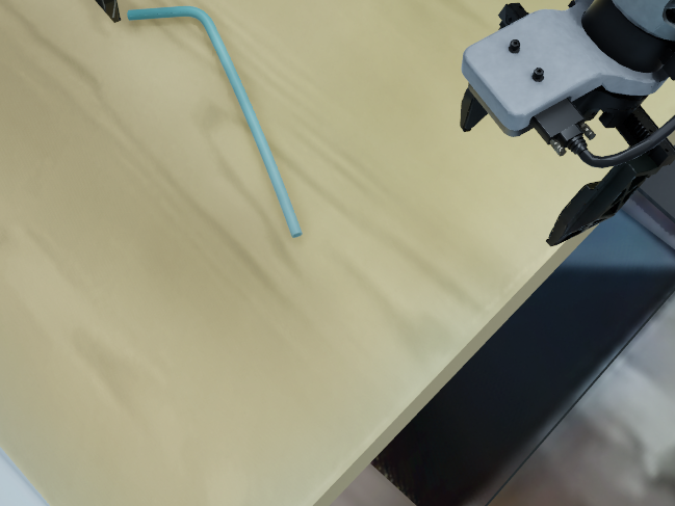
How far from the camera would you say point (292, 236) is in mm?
1011

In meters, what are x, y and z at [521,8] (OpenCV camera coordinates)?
(0.100, -0.133, 0.839)

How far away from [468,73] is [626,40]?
83 mm

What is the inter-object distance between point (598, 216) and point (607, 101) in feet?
0.217

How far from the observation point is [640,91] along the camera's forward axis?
0.795 m

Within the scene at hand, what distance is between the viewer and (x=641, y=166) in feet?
2.667

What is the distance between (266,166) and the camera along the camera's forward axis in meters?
1.028

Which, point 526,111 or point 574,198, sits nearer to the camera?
point 526,111

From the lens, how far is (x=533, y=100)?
75.7 cm

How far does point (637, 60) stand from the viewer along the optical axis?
30.97 inches

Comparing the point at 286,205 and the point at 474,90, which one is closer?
the point at 474,90

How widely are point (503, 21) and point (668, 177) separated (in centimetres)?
89.3

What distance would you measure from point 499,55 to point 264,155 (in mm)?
294

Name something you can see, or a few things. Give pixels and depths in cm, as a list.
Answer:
- teal bent straw (200,17): 107.4 cm

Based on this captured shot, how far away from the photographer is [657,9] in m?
0.758

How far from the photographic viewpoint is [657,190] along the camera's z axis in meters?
1.687

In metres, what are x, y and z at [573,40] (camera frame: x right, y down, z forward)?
(0.119, -0.107, 0.777)

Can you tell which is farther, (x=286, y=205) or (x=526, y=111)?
(x=286, y=205)
